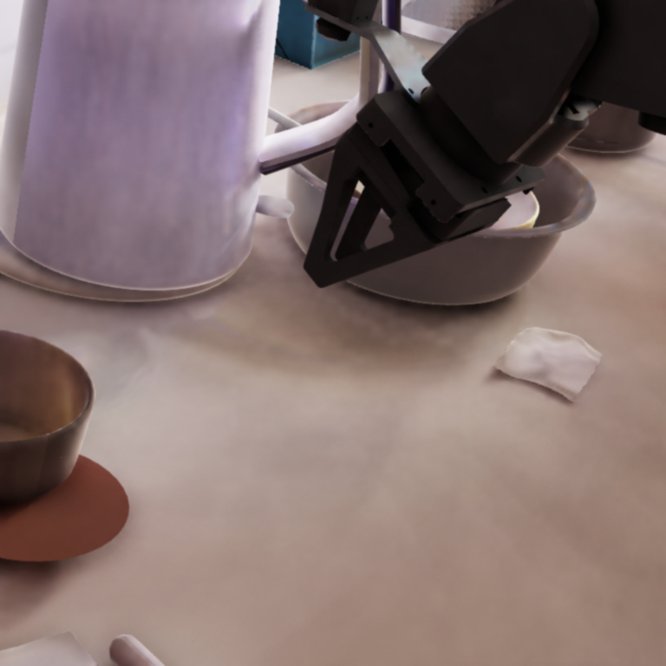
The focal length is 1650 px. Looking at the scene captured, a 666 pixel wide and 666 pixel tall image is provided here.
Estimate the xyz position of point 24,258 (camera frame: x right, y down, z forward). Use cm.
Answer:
(-18.2, -4.4, 97.4)

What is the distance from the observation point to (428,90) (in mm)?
759

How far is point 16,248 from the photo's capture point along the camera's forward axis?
3.221ft

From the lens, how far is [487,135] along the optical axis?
0.725 m

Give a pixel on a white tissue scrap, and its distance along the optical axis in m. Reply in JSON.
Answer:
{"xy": [552, 363], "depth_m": 0.999}

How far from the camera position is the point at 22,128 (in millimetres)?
944

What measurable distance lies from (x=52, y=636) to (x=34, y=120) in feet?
1.133

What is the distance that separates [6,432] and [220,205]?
204 mm

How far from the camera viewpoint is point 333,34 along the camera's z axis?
786 mm

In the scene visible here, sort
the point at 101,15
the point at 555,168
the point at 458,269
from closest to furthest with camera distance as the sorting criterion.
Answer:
the point at 101,15, the point at 458,269, the point at 555,168

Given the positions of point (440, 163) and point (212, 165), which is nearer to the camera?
point (440, 163)

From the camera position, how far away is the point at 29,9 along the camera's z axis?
923mm

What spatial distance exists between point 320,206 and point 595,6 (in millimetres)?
372

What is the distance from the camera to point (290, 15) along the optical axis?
1.389 metres

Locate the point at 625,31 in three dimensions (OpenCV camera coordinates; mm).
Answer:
(123, -127, 694)

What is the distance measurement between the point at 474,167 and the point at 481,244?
27.3cm

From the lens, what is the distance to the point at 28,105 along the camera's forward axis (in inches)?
36.84
